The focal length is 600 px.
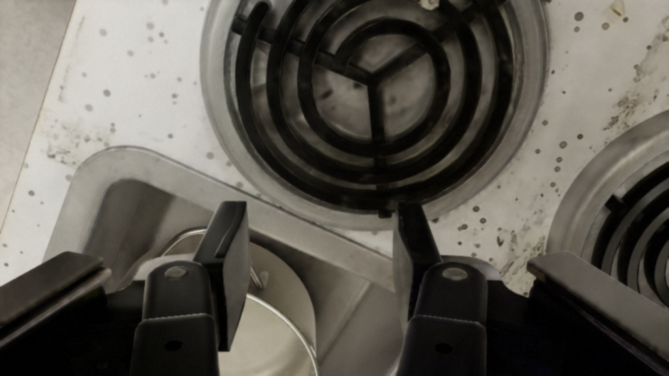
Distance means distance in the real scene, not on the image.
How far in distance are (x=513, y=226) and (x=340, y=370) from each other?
5.72 inches

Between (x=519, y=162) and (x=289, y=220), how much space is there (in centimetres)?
10.2

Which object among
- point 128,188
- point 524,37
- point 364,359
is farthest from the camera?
point 364,359

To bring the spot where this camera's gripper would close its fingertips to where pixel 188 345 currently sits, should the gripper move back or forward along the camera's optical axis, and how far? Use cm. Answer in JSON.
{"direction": "back", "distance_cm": 7.6}

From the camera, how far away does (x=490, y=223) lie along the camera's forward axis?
10.53 inches

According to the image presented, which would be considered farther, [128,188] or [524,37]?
[128,188]

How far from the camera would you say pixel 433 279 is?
0.111 meters

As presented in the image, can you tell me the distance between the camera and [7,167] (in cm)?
87.4

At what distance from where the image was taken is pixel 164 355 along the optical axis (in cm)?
8.3

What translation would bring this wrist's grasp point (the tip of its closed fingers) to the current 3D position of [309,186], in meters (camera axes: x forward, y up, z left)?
(0.079, 0.012, 0.007)

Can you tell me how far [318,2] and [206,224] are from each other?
0.537 ft

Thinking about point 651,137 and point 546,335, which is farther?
point 651,137

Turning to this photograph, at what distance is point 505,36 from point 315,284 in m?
0.196

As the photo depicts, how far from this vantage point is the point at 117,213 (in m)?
0.298

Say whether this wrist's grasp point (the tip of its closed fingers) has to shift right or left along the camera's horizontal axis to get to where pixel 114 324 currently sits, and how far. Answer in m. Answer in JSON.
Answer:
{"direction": "left", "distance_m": 0.036}

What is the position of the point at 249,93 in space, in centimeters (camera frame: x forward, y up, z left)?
(22.4, 3.5, 3.1)

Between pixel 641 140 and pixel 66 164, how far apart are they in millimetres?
237

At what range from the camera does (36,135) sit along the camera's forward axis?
25.1 centimetres

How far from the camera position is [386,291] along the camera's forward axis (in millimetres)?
338

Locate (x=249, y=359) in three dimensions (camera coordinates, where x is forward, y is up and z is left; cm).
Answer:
(38.1, -10.8, 5.4)

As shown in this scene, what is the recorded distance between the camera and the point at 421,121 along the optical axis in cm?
23.0

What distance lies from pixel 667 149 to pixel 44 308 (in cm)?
23.2

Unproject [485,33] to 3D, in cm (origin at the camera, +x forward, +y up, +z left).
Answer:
(22.7, 5.8, -5.7)

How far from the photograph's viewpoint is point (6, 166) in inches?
34.37

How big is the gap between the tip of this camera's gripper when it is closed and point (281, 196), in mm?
91

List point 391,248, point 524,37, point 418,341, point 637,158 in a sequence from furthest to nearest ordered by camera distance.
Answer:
point 391,248 → point 637,158 → point 524,37 → point 418,341

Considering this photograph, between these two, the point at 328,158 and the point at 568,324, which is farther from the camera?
the point at 328,158
